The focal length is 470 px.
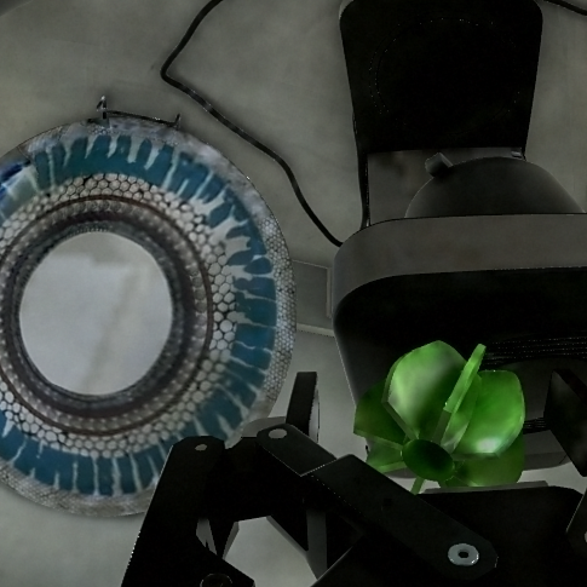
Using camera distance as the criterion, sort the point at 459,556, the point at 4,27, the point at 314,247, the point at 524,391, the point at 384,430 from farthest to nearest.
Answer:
1. the point at 314,247
2. the point at 4,27
3. the point at 524,391
4. the point at 384,430
5. the point at 459,556

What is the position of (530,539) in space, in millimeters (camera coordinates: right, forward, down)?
(44, 71, 45)

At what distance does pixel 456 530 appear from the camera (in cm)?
6.8

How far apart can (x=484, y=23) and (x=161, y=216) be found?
1.199 feet

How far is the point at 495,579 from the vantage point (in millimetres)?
63

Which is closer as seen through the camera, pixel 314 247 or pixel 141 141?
pixel 141 141

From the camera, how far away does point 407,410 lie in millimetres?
135

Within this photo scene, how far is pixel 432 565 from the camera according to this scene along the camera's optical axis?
6.2cm

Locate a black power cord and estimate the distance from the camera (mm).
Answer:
[315, 218], 516 mm

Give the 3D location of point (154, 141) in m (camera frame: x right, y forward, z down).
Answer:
(-0.155, 0.485, -0.171)

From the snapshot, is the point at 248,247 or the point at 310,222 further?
the point at 310,222

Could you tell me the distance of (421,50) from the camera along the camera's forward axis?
35.9 cm

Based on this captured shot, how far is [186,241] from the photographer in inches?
19.19

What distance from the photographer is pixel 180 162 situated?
1.621 feet

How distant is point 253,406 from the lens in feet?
1.572

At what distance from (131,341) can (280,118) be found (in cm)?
28.1

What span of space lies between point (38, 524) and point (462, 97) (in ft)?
1.998
